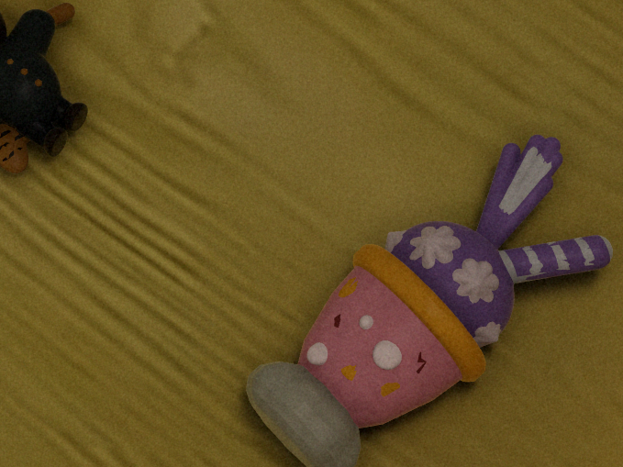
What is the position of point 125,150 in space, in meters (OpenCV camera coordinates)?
(-0.052, -0.023, 0.951)

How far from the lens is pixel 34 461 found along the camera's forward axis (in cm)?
91.8

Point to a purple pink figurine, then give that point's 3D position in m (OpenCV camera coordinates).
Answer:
[428, 281], at (0.031, 0.013, 0.897)

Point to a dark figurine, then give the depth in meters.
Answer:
[20, 83], 0.939 meters

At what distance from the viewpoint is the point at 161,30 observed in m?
0.964

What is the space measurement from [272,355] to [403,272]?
5.2 centimetres

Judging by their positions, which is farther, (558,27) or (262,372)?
(558,27)

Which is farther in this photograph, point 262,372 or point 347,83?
point 347,83

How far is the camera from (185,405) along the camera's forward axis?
0.923m

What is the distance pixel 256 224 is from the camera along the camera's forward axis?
94.1 centimetres

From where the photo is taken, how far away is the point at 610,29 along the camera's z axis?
37.76 inches

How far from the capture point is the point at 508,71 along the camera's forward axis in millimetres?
955

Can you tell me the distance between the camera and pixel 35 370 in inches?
36.53

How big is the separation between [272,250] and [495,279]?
0.235 feet

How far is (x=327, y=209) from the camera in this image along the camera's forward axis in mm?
942

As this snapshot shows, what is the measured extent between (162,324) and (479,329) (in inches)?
3.56

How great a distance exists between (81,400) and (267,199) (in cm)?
7.6

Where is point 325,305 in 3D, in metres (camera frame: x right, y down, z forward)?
(0.004, 0.019, 0.908)
